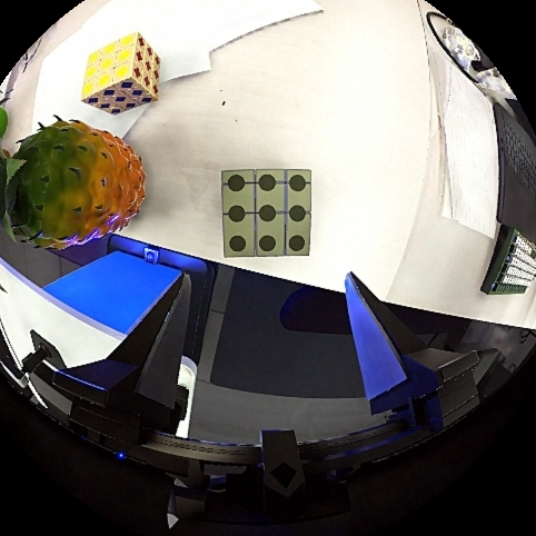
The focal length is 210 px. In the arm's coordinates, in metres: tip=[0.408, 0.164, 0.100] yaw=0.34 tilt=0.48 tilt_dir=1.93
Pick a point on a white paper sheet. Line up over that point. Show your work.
White paper sheet: at (225, 18)
Spot straight below the gripper: (262, 245)
Gap right in the picture ≈ -0.040 m
Gap up in the picture ≈ 0.260 m
Picture right, in the arm's axes = (cos(yaw), sin(yaw)) = (cos(0.34), sin(0.34)) = (0.943, 0.333)
Picture up, in the arm's axes = (-sin(yaw), cos(yaw)) = (-0.333, 0.943)
Move = gap right × picture right + gap up × picture up = -0.040 × (0.943, 0.333) + 0.260 × (-0.333, 0.943) = (-0.124, 0.232) m
Goal = tip + move = (0.408, 0.164) + (-0.124, 0.232) = (0.284, 0.396) m
Length of the move = √((-0.124)² + 0.232²) = 0.263 m
Lined up to begin with (within 0.02 m)? 0.263 ≥ 0.02, so no
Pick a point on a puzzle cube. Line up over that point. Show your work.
Puzzle cube: at (284, 211)
Spot straight below the gripper: (262, 245)
Gap right in the picture ≈ 0.012 m
Gap up in the picture ≈ 0.036 m
Picture right, in the arm's axes = (cos(yaw), sin(yaw)) = (cos(0.34), sin(0.34)) = (0.943, 0.333)
Picture up, in the arm's axes = (-sin(yaw), cos(yaw)) = (-0.333, 0.943)
Move = gap right × picture right + gap up × picture up = 0.012 × (0.943, 0.333) + 0.036 × (-0.333, 0.943) = (-0.001, 0.038) m
Goal = tip + move = (0.408, 0.164) + (-0.001, 0.038) = (0.407, 0.202) m
Length of the move = √((-0.001)² + 0.038²) = 0.038 m
Lined up to begin with (within 0.02 m)? 0.038 ≥ 0.02, so no
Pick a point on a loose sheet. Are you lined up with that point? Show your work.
Loose sheet: at (254, 22)
Spot straight below the gripper: (262, 245)
Gap right in the picture ≈ -0.008 m
Gap up in the picture ≈ 0.250 m
Picture right, in the arm's axes = (cos(yaw), sin(yaw)) = (cos(0.34), sin(0.34)) = (0.943, 0.333)
Picture up, in the arm's axes = (-sin(yaw), cos(yaw)) = (-0.333, 0.943)
Move = gap right × picture right + gap up × picture up = -0.008 × (0.943, 0.333) + 0.250 × (-0.333, 0.943) = (-0.091, 0.233) m
Goal = tip + move = (0.408, 0.164) + (-0.091, 0.233) = (0.317, 0.397) m
Length of the move = √((-0.091)² + 0.233²) = 0.250 m
Lined up (within 0.02 m)? 0.250 ≥ 0.02, so no
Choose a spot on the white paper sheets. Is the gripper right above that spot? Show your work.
White paper sheets: at (470, 189)
Spot straight below the gripper: (262, 245)
Gap right in the picture ≈ 0.291 m
Gap up in the picture ≈ 0.086 m
Picture right, in the arm's axes = (cos(yaw), sin(yaw)) = (cos(0.34), sin(0.34)) = (0.943, 0.333)
Picture up, in the arm's axes = (-sin(yaw), cos(yaw)) = (-0.333, 0.943)
Move = gap right × picture right + gap up × picture up = 0.291 × (0.943, 0.333) + 0.086 × (-0.333, 0.943) = (0.246, 0.178) m
Goal = tip + move = (0.408, 0.164) + (0.246, 0.178) = (0.654, 0.342) m
Length of the move = √(0.246² + 0.178²) = 0.304 m
Lined up (within 0.02 m)? 0.304 ≥ 0.02, so no
